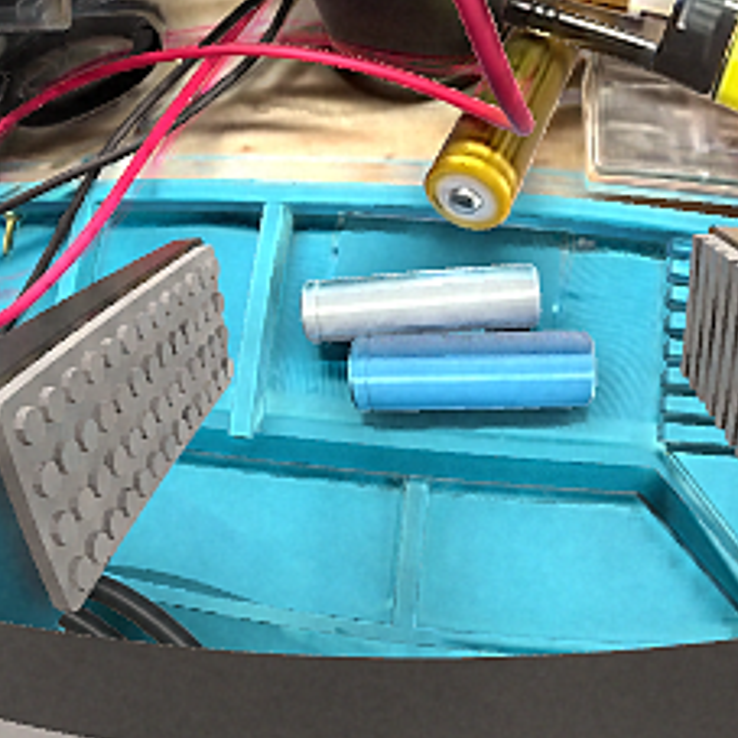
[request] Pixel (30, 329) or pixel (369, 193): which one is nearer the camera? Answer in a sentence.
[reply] The nearer to the camera, of pixel (30, 329) and pixel (369, 193), is pixel (30, 329).
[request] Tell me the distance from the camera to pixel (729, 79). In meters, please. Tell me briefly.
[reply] Along the camera's viewing axis, pixel (729, 79) is 0.119 metres out.
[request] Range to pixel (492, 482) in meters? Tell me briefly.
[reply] The camera's distance to pixel (492, 482) comes out to 0.138 metres.
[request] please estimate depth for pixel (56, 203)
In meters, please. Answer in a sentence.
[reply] In this image, the depth of pixel (56, 203) is roughly 0.164 metres.
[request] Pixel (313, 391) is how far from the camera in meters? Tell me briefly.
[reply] Looking through the camera, pixel (313, 391) is about 0.152 metres away.
